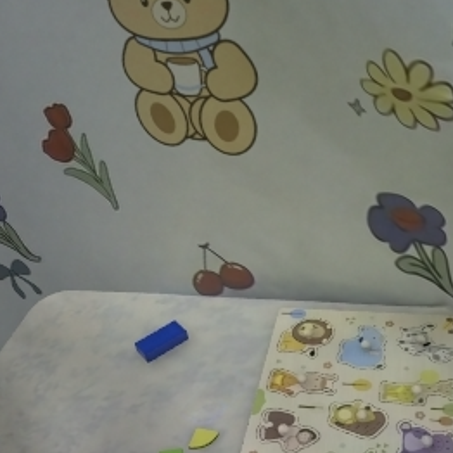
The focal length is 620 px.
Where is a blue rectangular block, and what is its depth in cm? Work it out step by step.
Location: (146, 350)
Opposite edges: (139, 354), (183, 328)
Size in the image = sqrt((183 - 139)**2 + (354 - 328)**2) = 51 px
True size ~ 6.4 cm
Distance from the camera = focal length * true size / size in the image = 620 * 6.4 / 51 = 77.8 cm
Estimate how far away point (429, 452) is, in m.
0.609
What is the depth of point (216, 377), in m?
0.736
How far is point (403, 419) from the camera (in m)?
0.644
